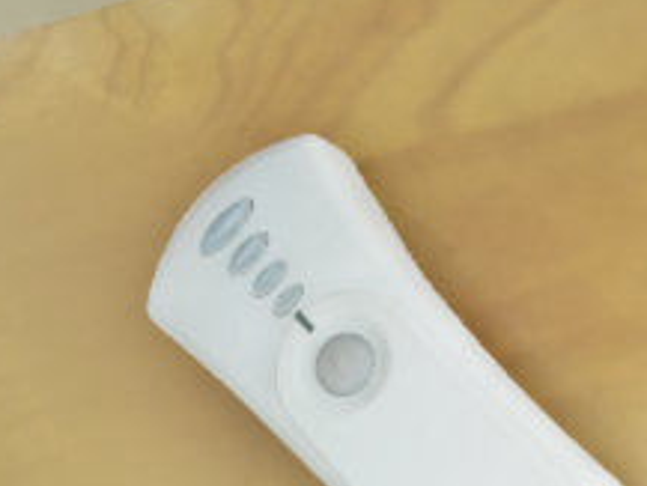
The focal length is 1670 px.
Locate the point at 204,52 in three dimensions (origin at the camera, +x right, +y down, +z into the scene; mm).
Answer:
(-32, -52, 466)

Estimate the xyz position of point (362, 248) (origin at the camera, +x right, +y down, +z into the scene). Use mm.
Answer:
(9, 1, 389)

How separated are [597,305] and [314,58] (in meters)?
0.109

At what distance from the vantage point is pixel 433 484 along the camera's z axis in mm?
364

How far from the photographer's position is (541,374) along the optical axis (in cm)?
39.3

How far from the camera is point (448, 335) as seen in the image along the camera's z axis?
14.76 inches

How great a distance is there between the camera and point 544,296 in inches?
15.66

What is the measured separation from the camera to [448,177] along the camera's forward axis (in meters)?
0.419

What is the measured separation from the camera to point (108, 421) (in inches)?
17.76

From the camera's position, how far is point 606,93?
0.403 meters

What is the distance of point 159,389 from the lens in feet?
1.463
